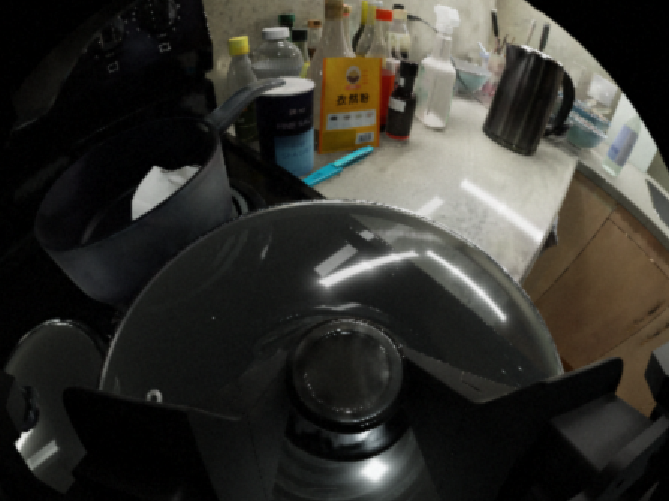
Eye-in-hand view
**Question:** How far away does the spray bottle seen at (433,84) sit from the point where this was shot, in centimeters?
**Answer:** 51 cm

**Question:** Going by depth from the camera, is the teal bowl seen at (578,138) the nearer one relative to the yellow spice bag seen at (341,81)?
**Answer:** Nope

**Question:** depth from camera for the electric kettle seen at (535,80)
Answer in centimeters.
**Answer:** 43 cm

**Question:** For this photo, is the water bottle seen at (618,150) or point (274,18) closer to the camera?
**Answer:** Point (274,18)

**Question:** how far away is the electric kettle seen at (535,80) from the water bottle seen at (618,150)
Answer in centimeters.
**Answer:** 45 cm

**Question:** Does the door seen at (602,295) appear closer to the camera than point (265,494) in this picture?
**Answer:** Nope

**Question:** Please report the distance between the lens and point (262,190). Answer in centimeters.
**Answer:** 33 cm

